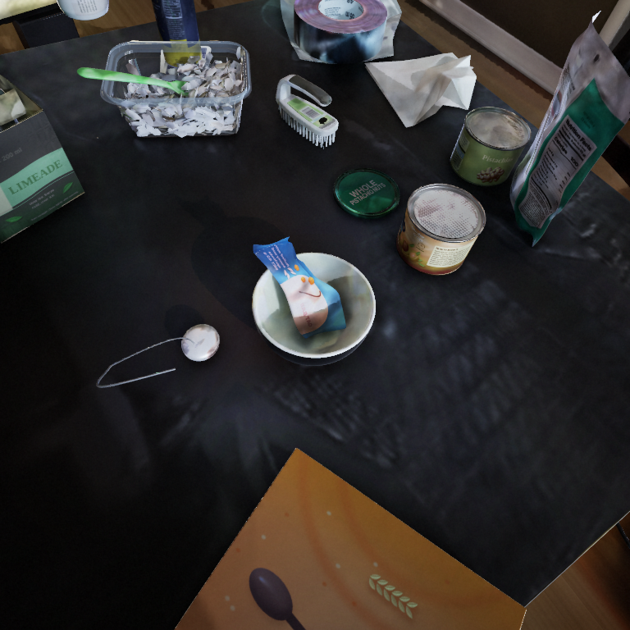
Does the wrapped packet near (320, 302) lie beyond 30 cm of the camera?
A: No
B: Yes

B

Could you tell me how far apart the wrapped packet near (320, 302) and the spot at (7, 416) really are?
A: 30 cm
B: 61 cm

A

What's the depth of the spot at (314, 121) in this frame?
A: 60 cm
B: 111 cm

A

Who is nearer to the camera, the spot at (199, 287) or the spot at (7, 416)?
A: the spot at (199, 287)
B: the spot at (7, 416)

B

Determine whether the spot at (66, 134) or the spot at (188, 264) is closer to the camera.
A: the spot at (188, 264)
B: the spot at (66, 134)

A

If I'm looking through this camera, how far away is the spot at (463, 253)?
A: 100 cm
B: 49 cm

B

